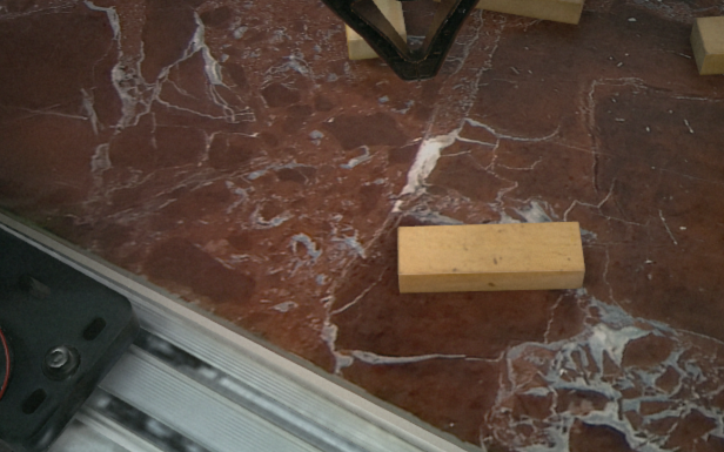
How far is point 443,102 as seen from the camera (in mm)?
472

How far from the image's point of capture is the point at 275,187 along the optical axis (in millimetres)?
450

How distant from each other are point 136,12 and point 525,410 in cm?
29.6

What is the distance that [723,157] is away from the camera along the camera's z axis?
44.1 cm

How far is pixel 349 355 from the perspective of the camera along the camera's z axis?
0.398 m

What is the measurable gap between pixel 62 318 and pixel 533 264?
189mm

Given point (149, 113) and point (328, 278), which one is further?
point (149, 113)

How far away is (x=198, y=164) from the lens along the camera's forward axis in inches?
18.15

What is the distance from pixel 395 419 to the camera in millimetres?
386

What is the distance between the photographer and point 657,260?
1.356ft

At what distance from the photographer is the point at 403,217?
0.435 meters

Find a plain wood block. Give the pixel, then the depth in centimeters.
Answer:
[441,263], 40.3 centimeters

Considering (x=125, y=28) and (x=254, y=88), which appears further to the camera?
(x=125, y=28)

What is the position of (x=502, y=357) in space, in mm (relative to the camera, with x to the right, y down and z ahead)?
(56, 52, 393)

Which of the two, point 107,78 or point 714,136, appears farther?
point 107,78

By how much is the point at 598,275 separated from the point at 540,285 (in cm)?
2.6

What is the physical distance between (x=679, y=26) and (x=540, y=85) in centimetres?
7.9

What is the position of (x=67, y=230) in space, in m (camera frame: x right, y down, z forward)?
(-0.132, 0.002, 0.445)
